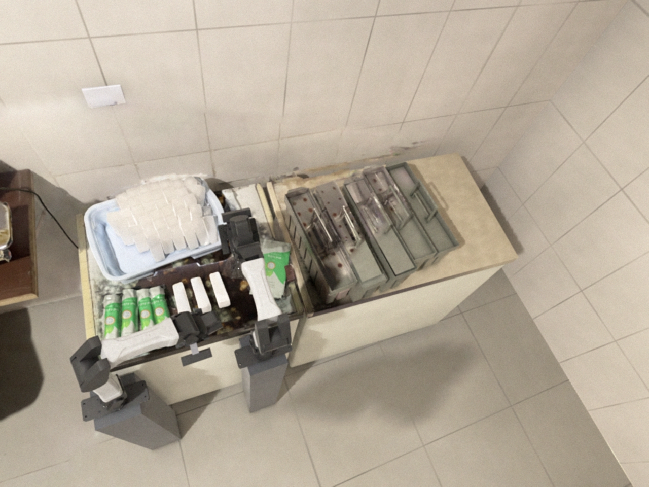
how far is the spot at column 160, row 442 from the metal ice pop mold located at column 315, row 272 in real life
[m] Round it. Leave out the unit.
1.2
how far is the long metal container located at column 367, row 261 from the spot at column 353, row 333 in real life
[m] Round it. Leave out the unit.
0.8
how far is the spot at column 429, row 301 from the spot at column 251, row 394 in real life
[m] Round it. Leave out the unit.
0.9
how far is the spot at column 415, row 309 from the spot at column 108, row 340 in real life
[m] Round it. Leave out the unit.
1.5
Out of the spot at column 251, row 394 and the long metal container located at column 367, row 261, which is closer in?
long metal container located at column 367, row 261
